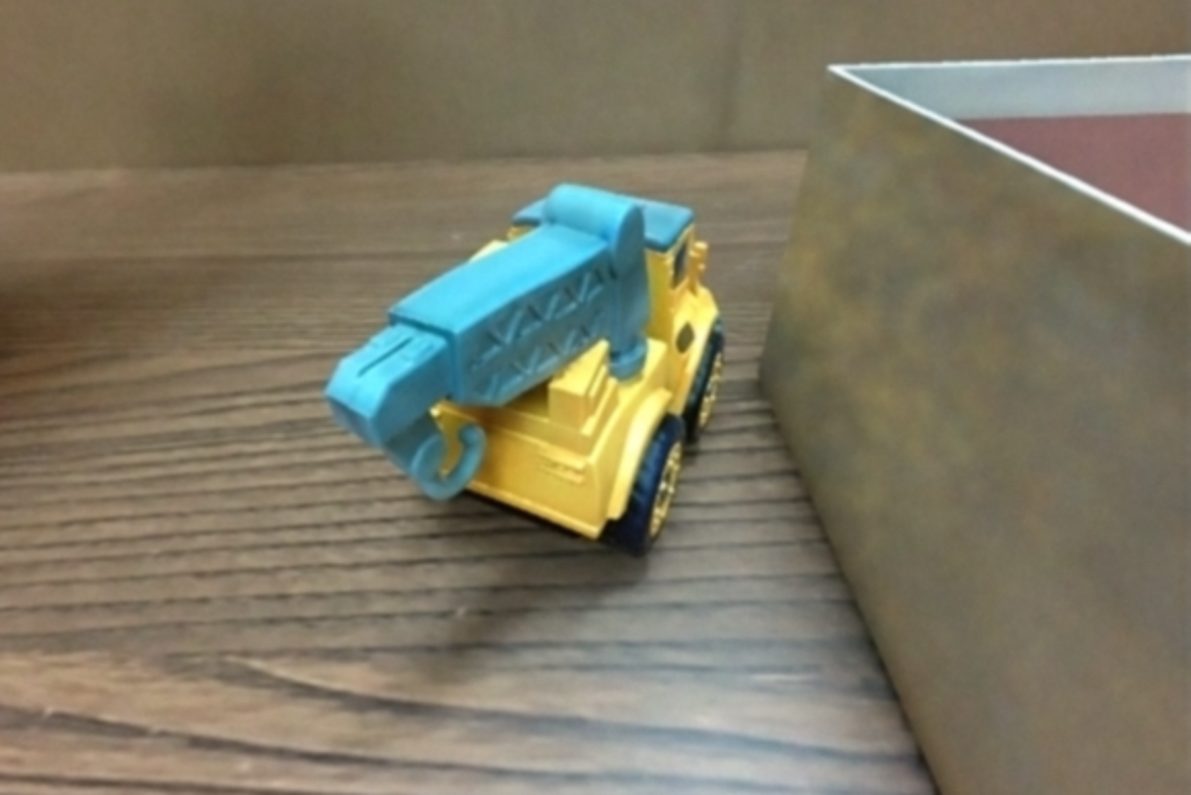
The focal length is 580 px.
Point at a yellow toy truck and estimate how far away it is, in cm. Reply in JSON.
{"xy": [584, 389], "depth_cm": 9.9}
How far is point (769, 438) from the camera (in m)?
0.171
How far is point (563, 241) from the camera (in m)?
0.099
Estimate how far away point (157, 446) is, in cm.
18.0
